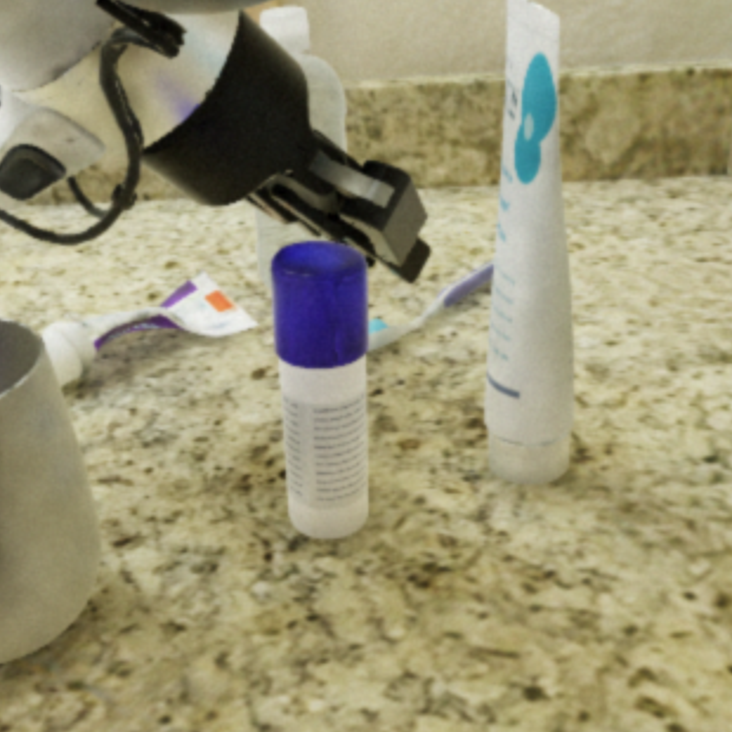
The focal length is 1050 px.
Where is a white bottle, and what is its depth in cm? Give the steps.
Position in the image: (312, 473)
Endpoints: (283, 448), (368, 445)
Size in pixels = √((368 − 283)² + (448 − 445)²) = 85 px
Actual size ≈ 3.3 cm
Depth = focal length × actual size / size in pixels = 1050 × 3.3 / 85 = 40.8 cm
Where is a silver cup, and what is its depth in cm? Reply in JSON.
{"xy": [17, 563], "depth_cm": 35.0}
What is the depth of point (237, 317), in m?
0.605
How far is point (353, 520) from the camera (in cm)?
42.8
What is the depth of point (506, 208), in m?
0.401
